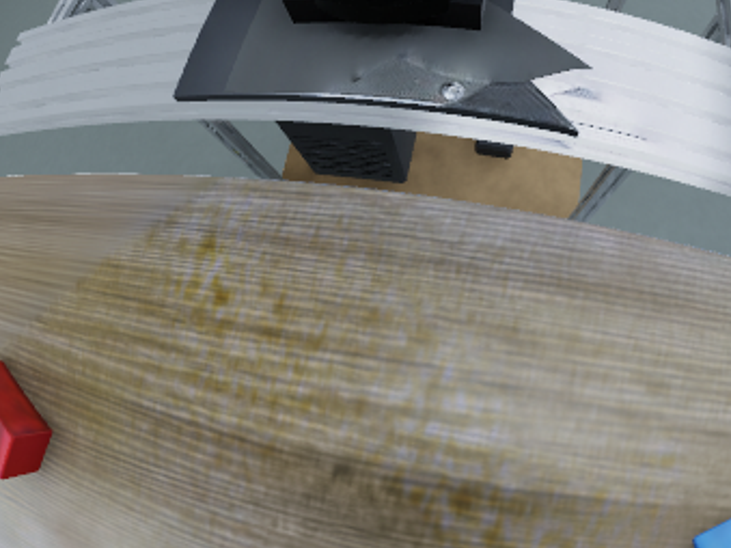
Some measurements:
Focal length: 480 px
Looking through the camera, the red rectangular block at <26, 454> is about 19.3 centimeters away.
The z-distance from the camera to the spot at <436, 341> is 17.8 centimeters.
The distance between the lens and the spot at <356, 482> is 17.4 centimeters.
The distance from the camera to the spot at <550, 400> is 16.5 centimeters.
